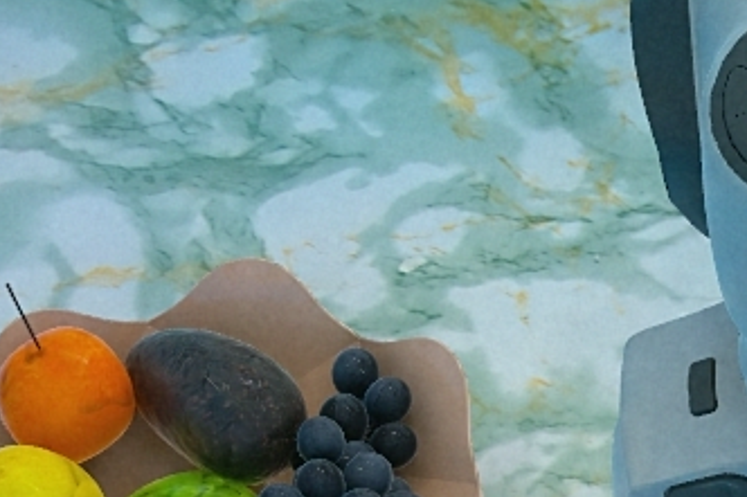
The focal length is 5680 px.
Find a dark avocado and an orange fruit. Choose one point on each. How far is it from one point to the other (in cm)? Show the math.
Dark avocado: pixel (203, 392), depth ≈ 217.2 cm
Orange fruit: pixel (57, 405), depth ≈ 218.2 cm
Gap in the image plane ≈ 5.7 cm
Depth gap = 218.2 − 217.2 = 1.0 cm
Total distance = √(gap in the image plane² + depth gap²) = √(5.7² + 1.0²) = 5.8 cm
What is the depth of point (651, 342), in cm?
185.3
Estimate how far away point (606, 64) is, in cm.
232.5
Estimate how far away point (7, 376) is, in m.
2.193
